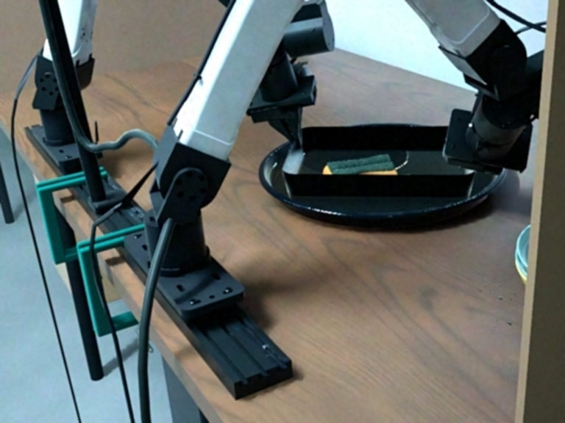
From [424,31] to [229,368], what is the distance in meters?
1.07

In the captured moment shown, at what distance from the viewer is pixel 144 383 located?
2.432 ft

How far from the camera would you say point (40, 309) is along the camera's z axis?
2295mm

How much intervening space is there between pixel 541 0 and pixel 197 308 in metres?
0.87

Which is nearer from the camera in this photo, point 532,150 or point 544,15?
point 532,150

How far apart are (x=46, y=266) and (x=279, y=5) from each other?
6.600 feet

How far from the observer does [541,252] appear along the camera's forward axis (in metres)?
0.27

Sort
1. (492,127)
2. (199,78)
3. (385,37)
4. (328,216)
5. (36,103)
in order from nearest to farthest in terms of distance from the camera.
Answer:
(199,78) < (492,127) < (328,216) < (36,103) < (385,37)

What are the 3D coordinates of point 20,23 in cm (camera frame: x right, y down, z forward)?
(-57.8, -41.7, 167.5)

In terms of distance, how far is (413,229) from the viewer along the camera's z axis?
3.186 ft

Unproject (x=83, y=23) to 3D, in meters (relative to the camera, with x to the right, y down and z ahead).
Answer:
(-0.294, -0.279, 1.121)

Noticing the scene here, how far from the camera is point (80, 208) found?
1.10 meters

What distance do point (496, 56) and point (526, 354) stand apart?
1.858 feet

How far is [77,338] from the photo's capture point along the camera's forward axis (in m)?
2.14

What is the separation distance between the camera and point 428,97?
1469 mm

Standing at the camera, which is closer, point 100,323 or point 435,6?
point 435,6

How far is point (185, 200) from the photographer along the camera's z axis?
766mm

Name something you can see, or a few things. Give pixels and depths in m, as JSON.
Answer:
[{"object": "rectangular black tray", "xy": [315, 138], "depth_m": 1.199}, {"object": "round black tray", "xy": [482, 187], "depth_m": 1.038}]
